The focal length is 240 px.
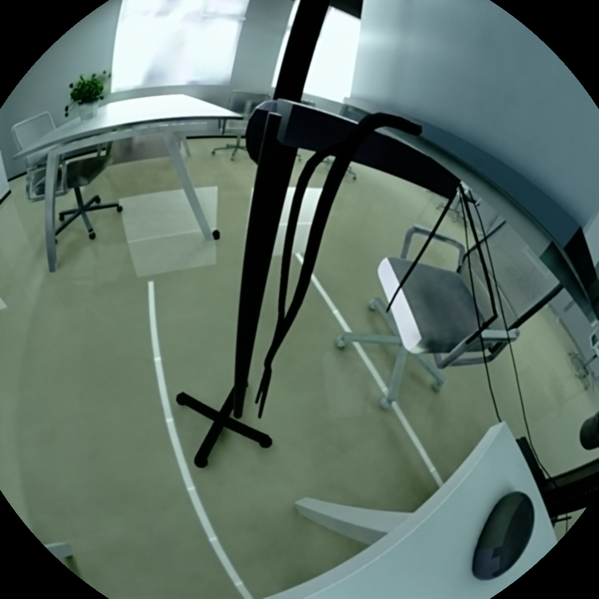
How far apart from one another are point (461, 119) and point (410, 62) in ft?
0.293

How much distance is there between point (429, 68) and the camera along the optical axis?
0.315 ft

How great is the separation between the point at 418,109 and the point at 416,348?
0.723 m

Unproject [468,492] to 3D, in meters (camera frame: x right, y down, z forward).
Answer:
(0.149, 0.170, 0.130)

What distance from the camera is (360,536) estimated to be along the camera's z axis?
27.0 cm

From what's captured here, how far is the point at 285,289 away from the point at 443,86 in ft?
0.598

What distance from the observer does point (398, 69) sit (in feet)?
0.432

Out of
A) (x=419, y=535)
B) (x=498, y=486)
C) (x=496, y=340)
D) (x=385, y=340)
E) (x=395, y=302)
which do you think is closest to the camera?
(x=419, y=535)

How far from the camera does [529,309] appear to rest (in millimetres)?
637

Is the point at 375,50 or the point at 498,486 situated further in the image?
the point at 375,50

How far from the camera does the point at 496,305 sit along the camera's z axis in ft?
2.619

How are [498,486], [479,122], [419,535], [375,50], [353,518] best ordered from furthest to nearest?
1. [353,518]
2. [375,50]
3. [498,486]
4. [419,535]
5. [479,122]

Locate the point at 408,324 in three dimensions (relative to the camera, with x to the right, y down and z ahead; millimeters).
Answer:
(357, 83, 743)

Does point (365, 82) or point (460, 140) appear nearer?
point (460, 140)

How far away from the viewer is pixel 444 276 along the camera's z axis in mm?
947

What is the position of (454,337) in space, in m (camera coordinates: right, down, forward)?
(0.536, 0.132, 0.720)

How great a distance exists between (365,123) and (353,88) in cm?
28.0

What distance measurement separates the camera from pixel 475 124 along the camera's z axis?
0.262 ft

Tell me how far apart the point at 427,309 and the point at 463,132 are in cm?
76.8

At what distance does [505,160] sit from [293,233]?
121 mm

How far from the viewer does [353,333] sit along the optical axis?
3.577ft

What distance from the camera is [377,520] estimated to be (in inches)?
10.12
